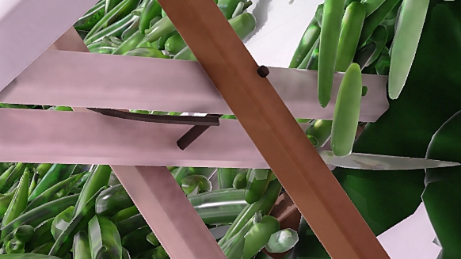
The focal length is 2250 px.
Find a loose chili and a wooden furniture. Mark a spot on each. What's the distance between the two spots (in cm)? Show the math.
Loose chili: at (188, 183), depth: about 191.2 cm
Wooden furniture: at (21, 29), depth: about 128.9 cm
Difference in the image plane: about 15.4 cm
Depth difference = 191.2 - 128.9 = 62.3 cm
Straight-line distance = sqrt(difference in the image plane^2 + depth difference^2) = sqrt(15.4^2 + 62.3^2) = 64.2 cm
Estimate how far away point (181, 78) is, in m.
1.441
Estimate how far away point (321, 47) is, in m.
1.530
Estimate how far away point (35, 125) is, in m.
1.417
